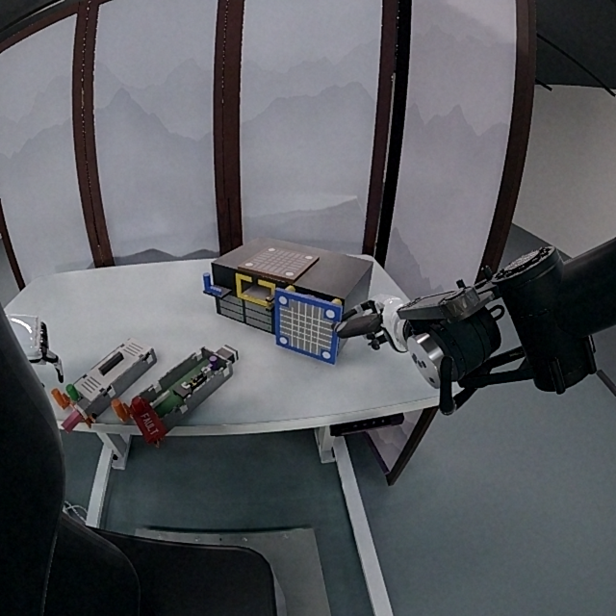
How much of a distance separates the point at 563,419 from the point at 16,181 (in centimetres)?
300.9

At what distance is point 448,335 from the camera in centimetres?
22.2

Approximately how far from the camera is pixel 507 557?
2.399 feet

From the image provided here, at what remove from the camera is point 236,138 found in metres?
0.741

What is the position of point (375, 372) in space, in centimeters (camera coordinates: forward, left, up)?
(51.2, -11.9, -11.2)

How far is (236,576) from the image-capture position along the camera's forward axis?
0.743 feet

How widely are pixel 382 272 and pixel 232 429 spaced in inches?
24.55

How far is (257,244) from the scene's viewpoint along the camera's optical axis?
65.6 cm

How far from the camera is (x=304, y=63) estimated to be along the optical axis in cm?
65.0

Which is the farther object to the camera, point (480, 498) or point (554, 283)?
point (480, 498)

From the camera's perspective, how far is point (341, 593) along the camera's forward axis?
0.711 m

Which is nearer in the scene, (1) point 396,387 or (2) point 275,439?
(1) point 396,387

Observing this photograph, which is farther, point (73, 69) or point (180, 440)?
point (180, 440)

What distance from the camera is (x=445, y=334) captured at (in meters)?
0.222

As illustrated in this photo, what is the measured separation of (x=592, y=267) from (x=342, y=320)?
372mm

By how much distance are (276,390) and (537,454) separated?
1.584m

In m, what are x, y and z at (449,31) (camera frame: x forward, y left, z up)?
(0.468, -0.358, 0.697)
